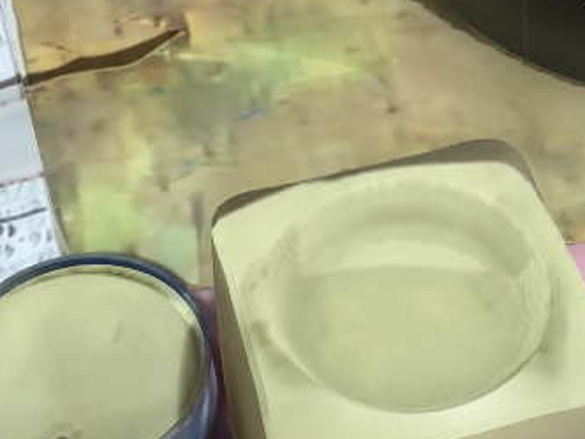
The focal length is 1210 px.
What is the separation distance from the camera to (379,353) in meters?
0.271

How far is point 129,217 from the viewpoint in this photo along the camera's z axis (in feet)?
1.318

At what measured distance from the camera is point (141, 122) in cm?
42.8

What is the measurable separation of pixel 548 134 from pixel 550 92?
21 mm

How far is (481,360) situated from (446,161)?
50mm

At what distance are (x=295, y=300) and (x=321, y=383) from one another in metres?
0.023

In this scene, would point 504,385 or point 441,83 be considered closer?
point 504,385

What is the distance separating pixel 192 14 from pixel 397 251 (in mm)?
203

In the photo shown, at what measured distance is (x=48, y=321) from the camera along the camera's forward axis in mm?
353

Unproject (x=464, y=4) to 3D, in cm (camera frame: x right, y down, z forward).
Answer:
(6.3, -7.9, 43.9)

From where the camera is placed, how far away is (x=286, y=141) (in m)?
0.420

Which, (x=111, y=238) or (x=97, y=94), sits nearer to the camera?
(x=111, y=238)

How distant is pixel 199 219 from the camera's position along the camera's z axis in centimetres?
40.0

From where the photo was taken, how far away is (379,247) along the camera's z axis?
0.948 feet

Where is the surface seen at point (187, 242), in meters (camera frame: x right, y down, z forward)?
(-0.034, 0.007, 0.394)

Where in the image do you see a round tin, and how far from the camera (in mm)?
(39, 358), 345 mm

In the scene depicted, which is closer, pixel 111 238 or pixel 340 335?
pixel 340 335

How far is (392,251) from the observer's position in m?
0.288
